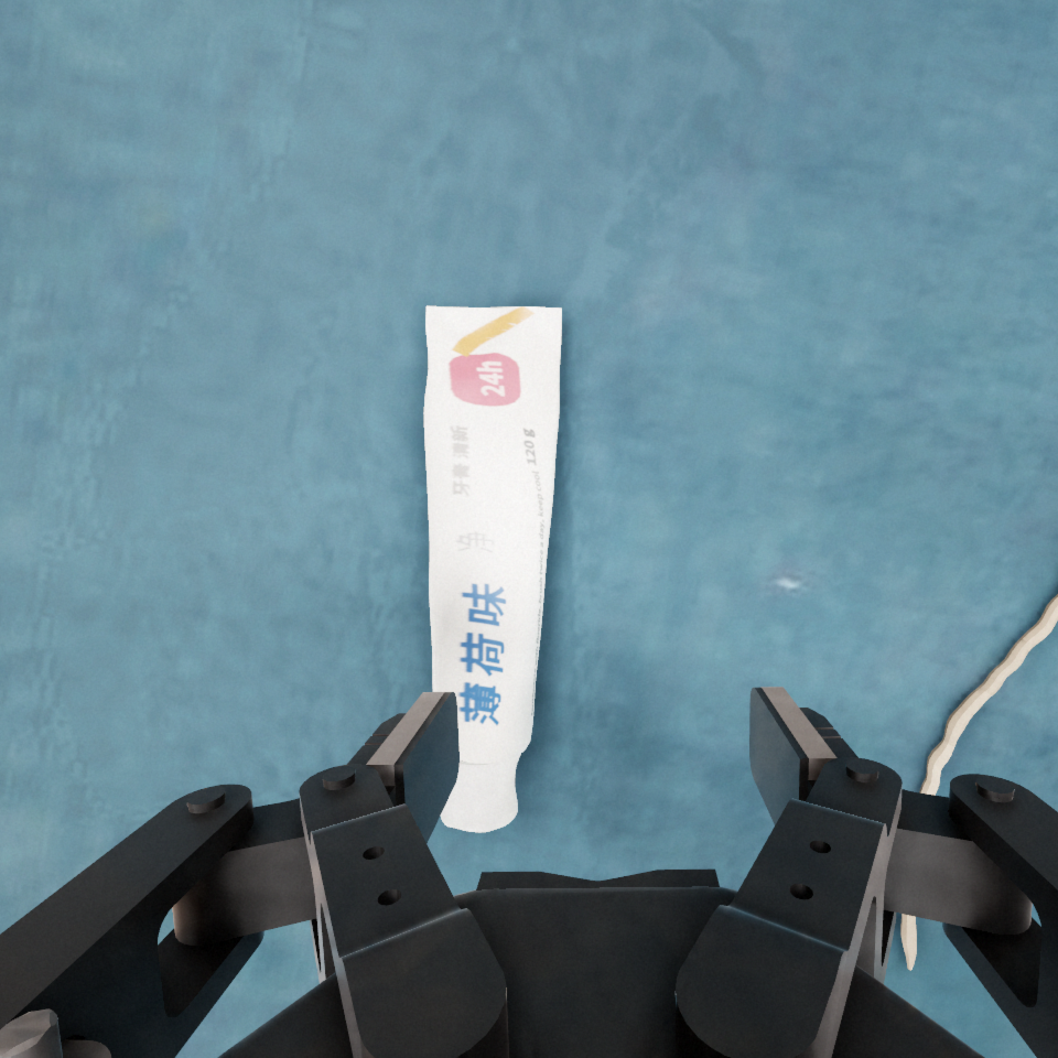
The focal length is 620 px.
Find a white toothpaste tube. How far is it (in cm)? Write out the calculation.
Pixel: (511, 435)
Opposite edges: (487, 763), (493, 307)
Span in the image = sqrt((493 - 487)**2 + (763 - 307)**2) = 456 px
Actual span ~ 16.0 cm
Distance from the camera = focal length * actual span / span in the image = 620 * 16.0 / 456 = 21.8 cm
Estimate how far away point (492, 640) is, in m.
0.21
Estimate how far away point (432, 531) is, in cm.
22.0
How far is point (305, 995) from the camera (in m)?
0.06
